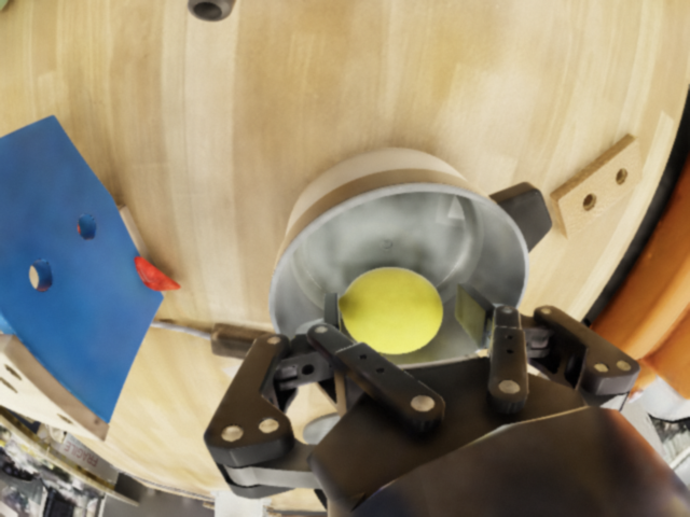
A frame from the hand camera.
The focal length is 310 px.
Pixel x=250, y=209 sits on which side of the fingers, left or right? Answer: From what I can see, left.
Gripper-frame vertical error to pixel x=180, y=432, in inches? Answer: Moving 11.2 inches down aligns it.
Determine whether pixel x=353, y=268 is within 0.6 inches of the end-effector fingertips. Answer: no
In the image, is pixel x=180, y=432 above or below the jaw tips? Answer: Pixel x=180, y=432 appears below the jaw tips in the image.
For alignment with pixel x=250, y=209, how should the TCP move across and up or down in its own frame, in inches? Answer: The gripper should go 3.3 inches left and 2.0 inches up.
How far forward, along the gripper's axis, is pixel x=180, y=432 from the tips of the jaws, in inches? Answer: About 5.0 inches along the axis.
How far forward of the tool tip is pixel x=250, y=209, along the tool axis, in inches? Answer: Around 0.5 inches forward.
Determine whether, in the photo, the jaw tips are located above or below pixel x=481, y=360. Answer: The jaw tips appear above pixel x=481, y=360 in the photo.
